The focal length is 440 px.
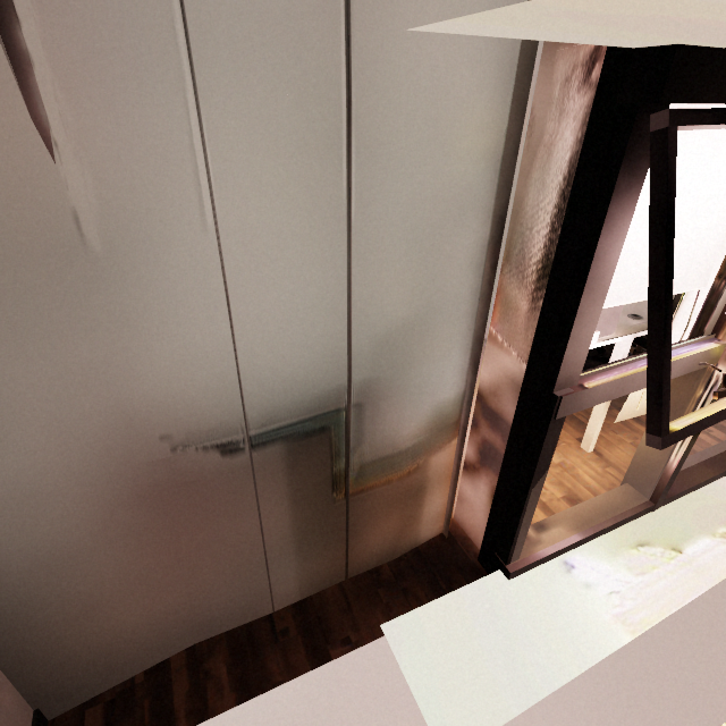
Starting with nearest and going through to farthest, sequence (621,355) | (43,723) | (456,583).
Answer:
(43,723)
(456,583)
(621,355)

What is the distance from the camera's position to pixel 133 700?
1404 millimetres

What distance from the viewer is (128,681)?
1450mm

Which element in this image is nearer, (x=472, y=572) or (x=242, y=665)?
(x=242, y=665)

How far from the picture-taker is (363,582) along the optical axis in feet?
5.759

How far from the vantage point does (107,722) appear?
135.5 centimetres

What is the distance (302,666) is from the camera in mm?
1494

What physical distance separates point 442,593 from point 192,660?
926 millimetres

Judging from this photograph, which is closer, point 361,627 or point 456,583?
point 361,627

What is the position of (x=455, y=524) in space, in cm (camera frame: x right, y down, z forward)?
(41.9, 73.2, 200.0)

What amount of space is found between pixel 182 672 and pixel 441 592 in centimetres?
95.5

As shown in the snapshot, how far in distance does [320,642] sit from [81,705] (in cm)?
76.2

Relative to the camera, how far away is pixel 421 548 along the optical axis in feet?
6.206

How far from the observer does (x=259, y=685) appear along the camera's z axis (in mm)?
1443

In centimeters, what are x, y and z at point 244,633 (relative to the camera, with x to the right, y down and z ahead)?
(-42.5, 97.0, 158.3)

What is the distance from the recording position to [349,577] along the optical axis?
1771mm

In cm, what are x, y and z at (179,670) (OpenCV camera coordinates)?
(-61.3, 103.0, 147.7)

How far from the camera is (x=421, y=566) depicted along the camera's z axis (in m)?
1.818

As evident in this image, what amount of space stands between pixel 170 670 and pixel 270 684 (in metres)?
0.342

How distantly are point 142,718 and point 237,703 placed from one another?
0.941ft

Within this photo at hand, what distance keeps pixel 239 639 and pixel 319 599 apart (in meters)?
0.306

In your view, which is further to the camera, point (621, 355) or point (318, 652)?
point (621, 355)

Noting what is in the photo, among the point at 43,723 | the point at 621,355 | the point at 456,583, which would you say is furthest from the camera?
the point at 621,355
